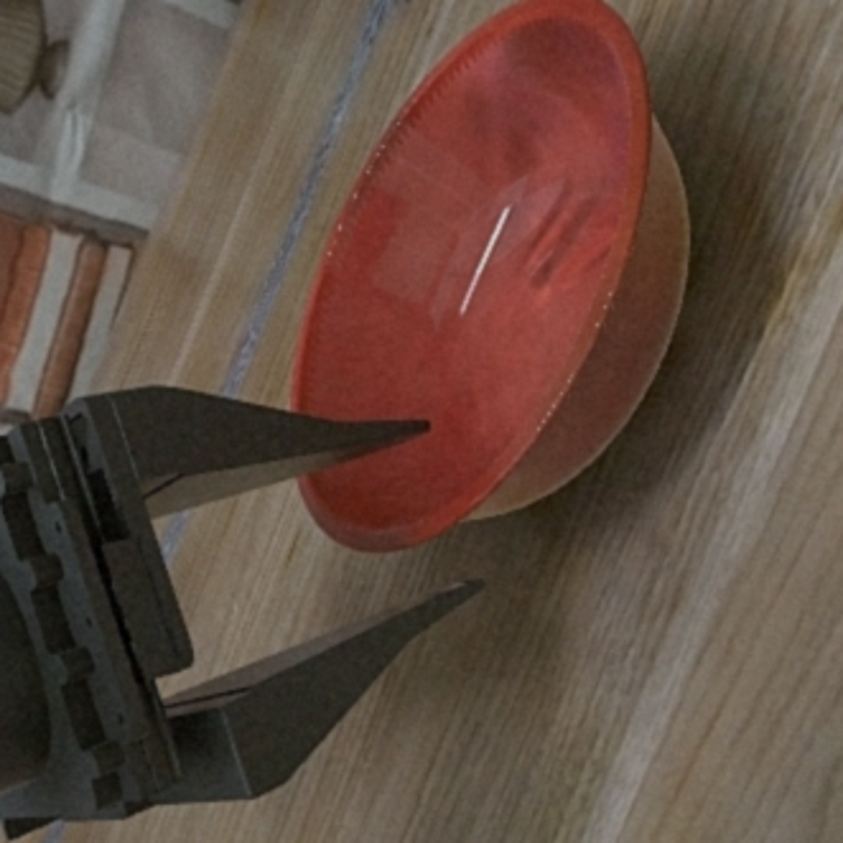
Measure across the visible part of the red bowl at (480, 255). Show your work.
Physical span: about 14.8 cm
Edge pixels: (394, 552), (612, 8)
Apparent span = sqrt((612 - 394)^2 + (552 - 8)^2) = 586 px
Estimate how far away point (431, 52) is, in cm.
47.9
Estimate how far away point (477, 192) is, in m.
0.363
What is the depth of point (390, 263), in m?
0.369
